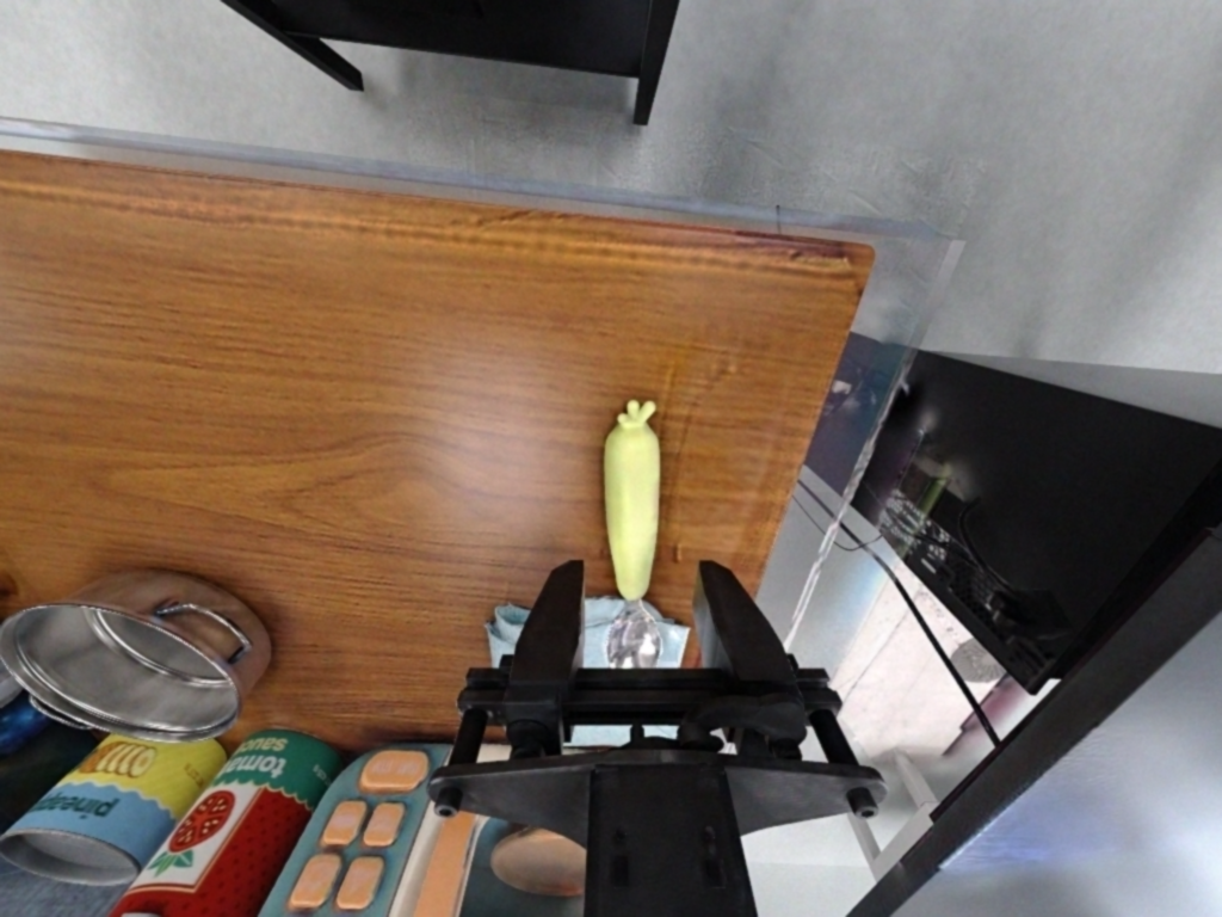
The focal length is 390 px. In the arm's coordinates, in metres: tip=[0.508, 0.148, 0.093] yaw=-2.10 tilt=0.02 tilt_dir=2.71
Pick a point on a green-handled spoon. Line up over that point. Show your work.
Green-handled spoon: pixel (622, 493)
Spot straight below the gripper: (635, 544)
Error right in the picture ≈ -0.006 m
Error up in the picture ≈ 0.023 m
Picture right, in the arm's axes = (cos(yaw), sin(yaw)) = (cos(-2.10), sin(-2.10)) = (-0.505, -0.863)
Picture up, in the arm's axes = (-sin(yaw), cos(yaw)) = (0.863, -0.505)
Move = error right × picture right + error up × picture up = -0.006 × (-0.505, -0.863) + 0.023 × (0.863, -0.505) = (0.023, -0.006) m
Target = tip + move = (0.508, 0.148) + (0.023, -0.006) = (0.531, 0.142) m
Length of the move = √(0.023² + (-0.006)²) = 0.024 m
Lined up already (within 0.02 m)? 0.024 ≥ 0.02, so no
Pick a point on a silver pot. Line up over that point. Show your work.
Silver pot: pixel (130, 670)
Spot straight below the gripper: (635, 544)
Error right in the picture ≈ -0.277 m
Error up in the picture ≈ -0.093 m
Picture right, in the arm's axes = (cos(yaw), sin(yaw)) = (cos(-2.10), sin(-2.10)) = (-0.505, -0.863)
Picture up, in the arm's axes = (-sin(yaw), cos(yaw)) = (0.863, -0.505)
Move = error right × picture right + error up × picture up = -0.277 × (-0.505, -0.863) + (-0.093) × (0.863, -0.505) = (0.060, 0.286) m
Target = tip + move = (0.508, 0.148) + (0.060, 0.286) = (0.568, 0.434) m
Length of the move = √(0.060² + 0.286²) = 0.292 m
Lined up already (within 0.02 m)? 0.292 ≥ 0.02, so no
